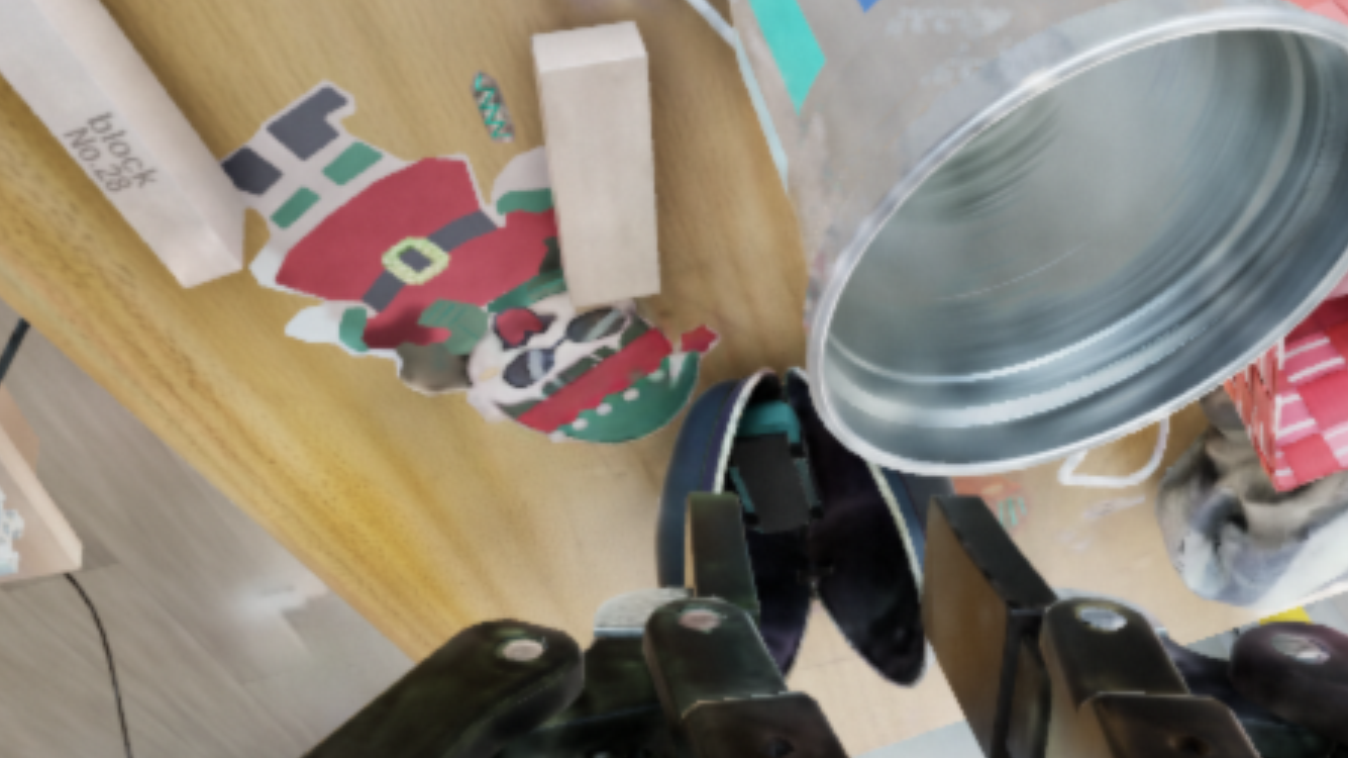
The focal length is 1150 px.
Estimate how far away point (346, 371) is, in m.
0.33
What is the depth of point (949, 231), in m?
0.25
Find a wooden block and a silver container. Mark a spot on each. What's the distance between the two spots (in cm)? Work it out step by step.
Wooden block: at (149, 147), depth ≈ 23.5 cm
Silver container: at (937, 80), depth ≈ 16.6 cm
Gap across the image ≈ 14.6 cm
Depth gap = 23.5 - 16.6 = 6.9 cm
Distance = sqrt(gap across the image^2 + depth gap^2) = sqrt(14.6^2 + 6.9^2) = 16.1 cm
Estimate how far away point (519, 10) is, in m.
0.26
